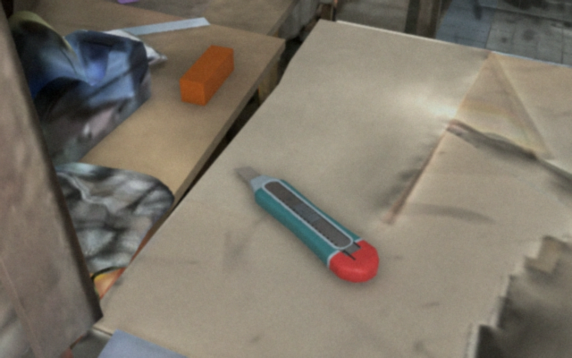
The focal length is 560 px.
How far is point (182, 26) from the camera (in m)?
0.81
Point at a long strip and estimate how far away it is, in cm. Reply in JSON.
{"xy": [173, 26], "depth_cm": 80.9}
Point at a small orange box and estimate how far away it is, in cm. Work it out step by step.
Position in the image: (200, 75)
Opposite edges: (194, 64), (221, 85)
Size in the image = sqrt((221 - 194)^2 + (85 - 64)^2) = 34 px
Physical size: about 4.1 cm
Depth = focal length * physical size / size in the image = 560 * 4.1 / 34 = 67.5 cm
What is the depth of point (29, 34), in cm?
52.0
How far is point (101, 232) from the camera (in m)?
0.44
